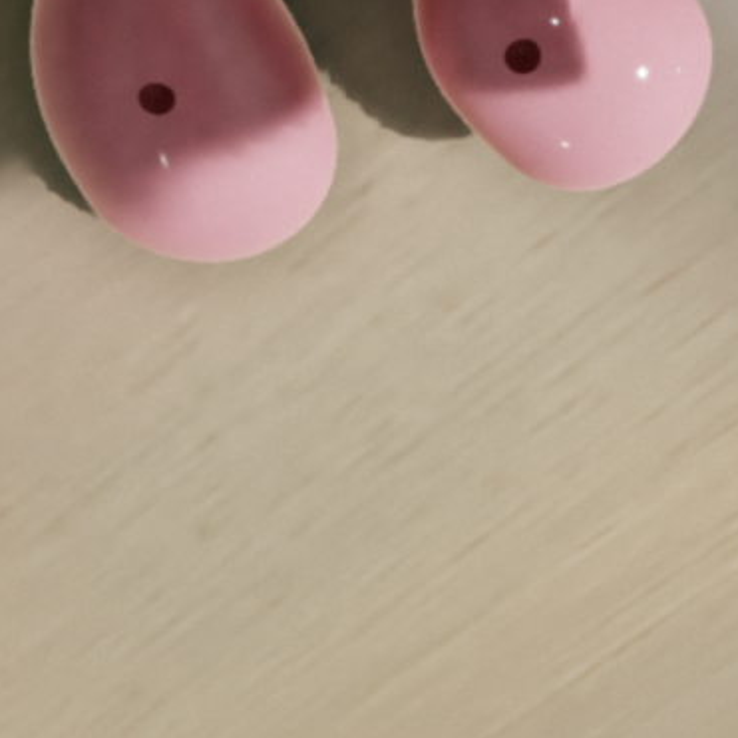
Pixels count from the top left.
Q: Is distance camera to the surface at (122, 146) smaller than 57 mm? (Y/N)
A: N
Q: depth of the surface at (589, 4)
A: 127 mm
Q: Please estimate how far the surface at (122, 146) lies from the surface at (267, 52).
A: 20 mm
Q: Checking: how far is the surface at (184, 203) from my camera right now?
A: 141 mm
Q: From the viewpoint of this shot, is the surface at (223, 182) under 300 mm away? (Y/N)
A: Y
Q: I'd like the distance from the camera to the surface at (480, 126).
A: 139 mm
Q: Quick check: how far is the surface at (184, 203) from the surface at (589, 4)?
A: 53 mm
